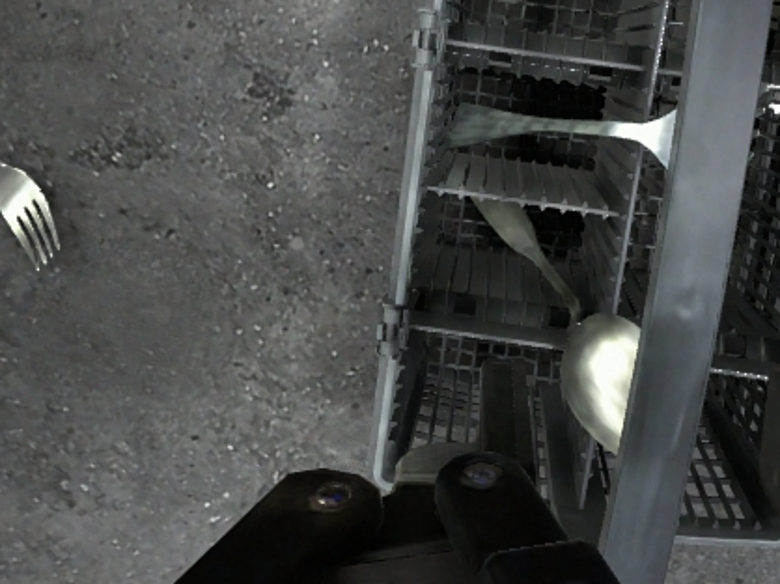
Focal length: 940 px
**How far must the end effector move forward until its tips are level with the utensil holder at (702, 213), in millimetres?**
Around 53 mm to go.

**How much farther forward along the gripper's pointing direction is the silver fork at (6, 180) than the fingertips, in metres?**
0.272 m from the fingertips.

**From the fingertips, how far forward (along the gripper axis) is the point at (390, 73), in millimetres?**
Something like 274 mm.

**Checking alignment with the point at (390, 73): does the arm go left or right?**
My answer: left.

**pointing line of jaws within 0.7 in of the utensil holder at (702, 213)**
no

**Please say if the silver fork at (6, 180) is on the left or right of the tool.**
It's left for the silver fork at (6, 180).

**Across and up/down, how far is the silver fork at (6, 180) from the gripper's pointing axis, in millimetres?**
It's 251 mm left and 19 mm down.

